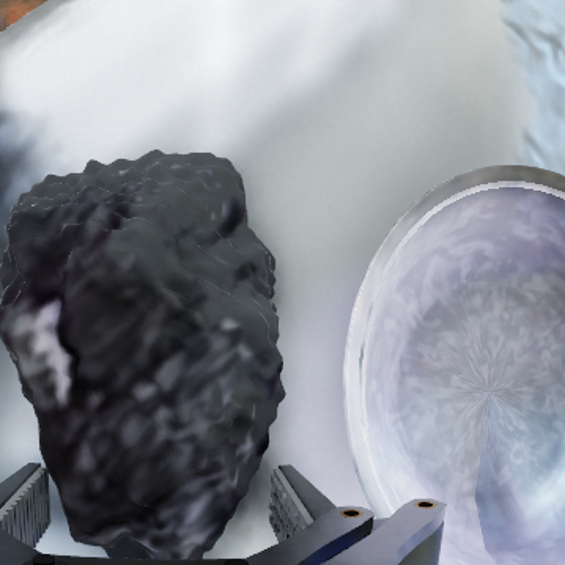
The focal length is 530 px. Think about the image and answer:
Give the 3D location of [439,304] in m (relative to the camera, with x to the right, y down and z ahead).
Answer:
(0.074, 0.010, 0.240)

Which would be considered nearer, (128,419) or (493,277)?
(128,419)

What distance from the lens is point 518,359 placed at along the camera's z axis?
243 mm

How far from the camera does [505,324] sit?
246mm

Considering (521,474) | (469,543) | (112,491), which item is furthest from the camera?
(521,474)

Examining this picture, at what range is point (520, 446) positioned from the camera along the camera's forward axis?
9.06 inches

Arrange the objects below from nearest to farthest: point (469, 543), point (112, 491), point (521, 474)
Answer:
1. point (112, 491)
2. point (469, 543)
3. point (521, 474)

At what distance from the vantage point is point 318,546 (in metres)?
0.101

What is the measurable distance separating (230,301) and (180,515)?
77 mm

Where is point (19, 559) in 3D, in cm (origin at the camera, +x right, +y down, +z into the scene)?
(-4.8, 5.4, 8.3)

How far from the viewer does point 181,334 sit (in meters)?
0.174

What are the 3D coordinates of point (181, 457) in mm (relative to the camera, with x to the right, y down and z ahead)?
(-32, 59, 168)

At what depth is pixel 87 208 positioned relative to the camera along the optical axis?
0.188m

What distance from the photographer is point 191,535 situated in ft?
0.556

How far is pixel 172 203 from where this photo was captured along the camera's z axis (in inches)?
7.63

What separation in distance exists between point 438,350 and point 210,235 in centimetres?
11.6

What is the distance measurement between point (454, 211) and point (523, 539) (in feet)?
0.470

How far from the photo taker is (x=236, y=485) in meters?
0.181

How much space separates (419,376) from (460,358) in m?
0.024

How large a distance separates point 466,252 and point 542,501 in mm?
121

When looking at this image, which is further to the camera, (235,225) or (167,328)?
(235,225)

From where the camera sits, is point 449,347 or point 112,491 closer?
point 112,491
